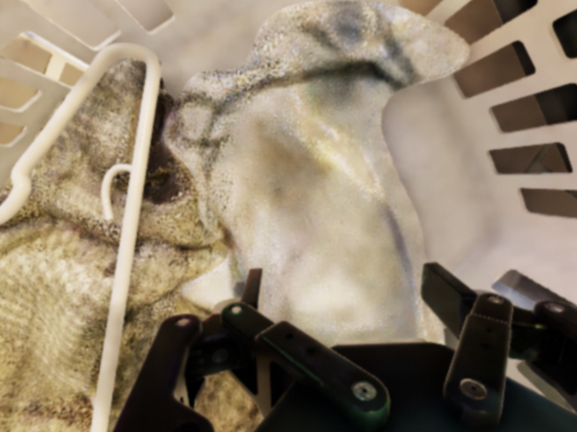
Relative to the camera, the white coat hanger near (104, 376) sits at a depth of 14.9cm.
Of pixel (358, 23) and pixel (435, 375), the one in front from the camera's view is pixel (435, 375).
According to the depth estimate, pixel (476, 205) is 25.1cm from the camera.
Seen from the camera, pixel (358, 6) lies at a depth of 16.4cm.
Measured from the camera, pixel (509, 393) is 7.6cm away.
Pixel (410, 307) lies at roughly 18.1cm from the camera.
